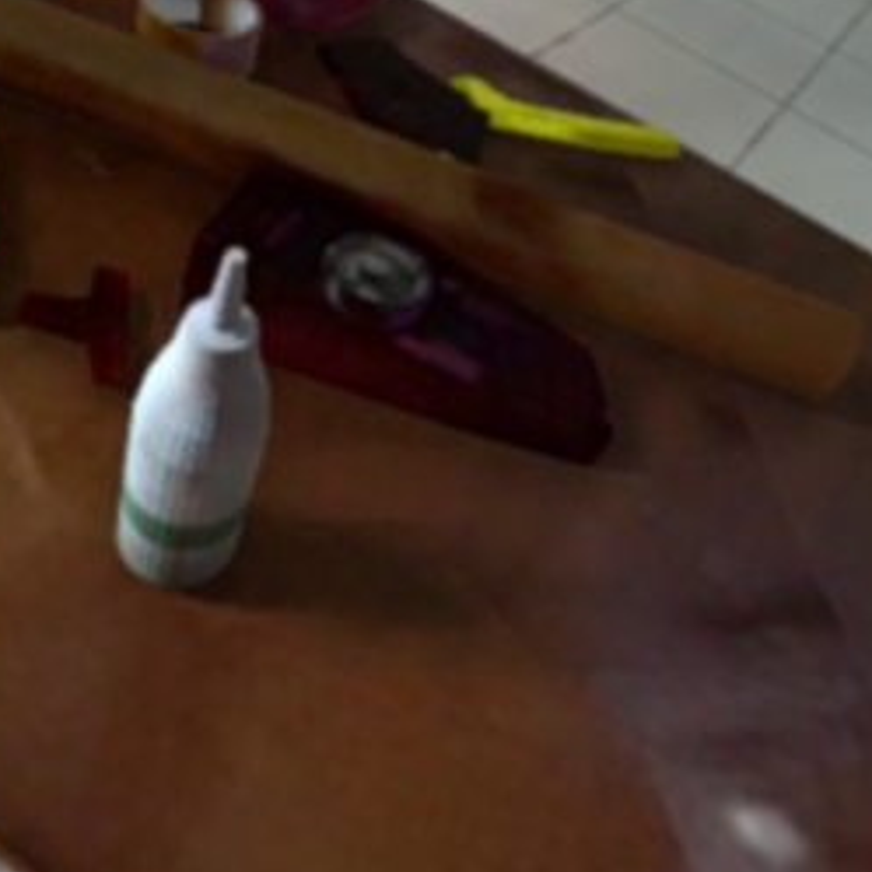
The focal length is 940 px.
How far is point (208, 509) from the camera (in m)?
0.175
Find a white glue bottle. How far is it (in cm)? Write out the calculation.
Pixel: (204, 407)
Edge pixels: (126, 452), (255, 474)
Size in the image = sqrt((255 - 126)**2 + (474 - 452)**2) = 131 px
Actual size ~ 2.4 cm
Depth = focal length * actual size / size in the image = 940 * 2.4 / 131 = 17.2 cm
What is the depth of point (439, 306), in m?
0.257
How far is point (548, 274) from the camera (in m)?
0.277
